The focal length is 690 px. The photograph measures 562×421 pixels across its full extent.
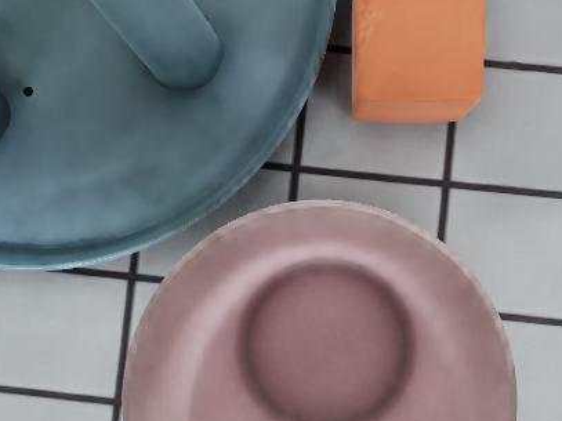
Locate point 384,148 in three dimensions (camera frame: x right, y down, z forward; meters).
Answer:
(0.033, -0.019, 0.216)

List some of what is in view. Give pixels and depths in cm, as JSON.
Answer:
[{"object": "orange block", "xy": [442, 20], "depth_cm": 18.2}, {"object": "pink cup", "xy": [376, 338], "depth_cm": 20.9}]

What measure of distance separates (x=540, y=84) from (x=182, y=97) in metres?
0.112

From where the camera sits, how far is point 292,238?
17.0 cm

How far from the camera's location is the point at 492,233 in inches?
8.34

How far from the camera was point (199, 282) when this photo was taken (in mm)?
153

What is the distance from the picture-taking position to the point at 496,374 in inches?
5.34

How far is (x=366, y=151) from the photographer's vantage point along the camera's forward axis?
217 millimetres

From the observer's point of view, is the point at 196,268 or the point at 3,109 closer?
the point at 196,268

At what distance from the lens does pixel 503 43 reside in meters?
0.215

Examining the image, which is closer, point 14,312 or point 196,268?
point 196,268

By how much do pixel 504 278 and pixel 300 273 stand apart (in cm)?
6.3

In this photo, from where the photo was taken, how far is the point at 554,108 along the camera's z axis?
212mm

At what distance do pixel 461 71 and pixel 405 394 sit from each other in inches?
3.68

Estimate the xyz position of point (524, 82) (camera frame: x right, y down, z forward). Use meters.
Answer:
(0.076, -0.040, 0.214)

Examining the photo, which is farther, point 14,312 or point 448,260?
point 14,312

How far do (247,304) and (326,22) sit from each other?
0.088 meters

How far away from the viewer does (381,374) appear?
8.20 inches
